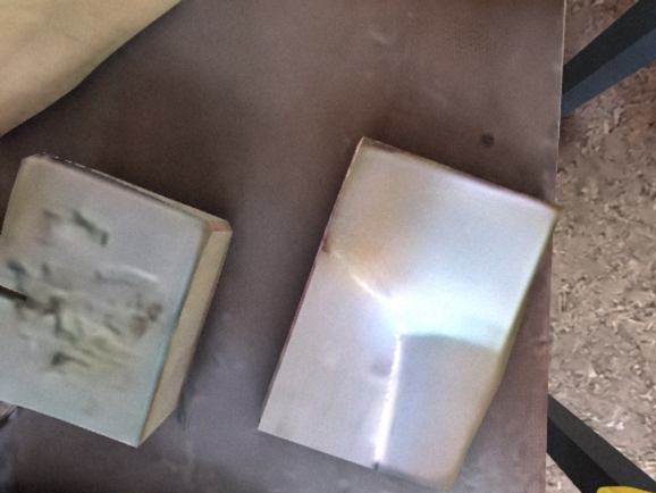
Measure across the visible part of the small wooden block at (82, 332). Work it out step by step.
True span ≈ 8.6 cm
Edges: (54, 417), (132, 184)
Apparent span = √((132 − 54)² + (417 − 184)²) = 246 px
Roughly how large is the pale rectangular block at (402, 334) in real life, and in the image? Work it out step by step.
True span ≈ 12.3 cm
Edges: (356, 463), (461, 171)
Apparent span = √((461 − 356)² + (463 − 171)²) = 310 px
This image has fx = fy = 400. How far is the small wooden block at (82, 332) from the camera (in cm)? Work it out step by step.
Depth = focal length × true span ÷ apparent span = 400 × 8.6 ÷ 246 = 14.0 cm
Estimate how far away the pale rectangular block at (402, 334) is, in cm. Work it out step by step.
Depth = focal length × true span ÷ apparent span = 400 × 12.3 ÷ 310 = 15.9 cm
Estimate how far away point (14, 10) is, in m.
0.122
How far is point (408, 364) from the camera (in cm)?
15.9
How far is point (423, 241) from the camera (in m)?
0.155
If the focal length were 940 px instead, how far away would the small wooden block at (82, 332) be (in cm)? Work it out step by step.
Depth = focal length × true span ÷ apparent span = 940 × 8.6 ÷ 246 = 32.9 cm
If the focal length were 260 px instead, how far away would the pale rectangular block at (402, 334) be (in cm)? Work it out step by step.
Depth = focal length × true span ÷ apparent span = 260 × 12.3 ÷ 310 = 10.3 cm
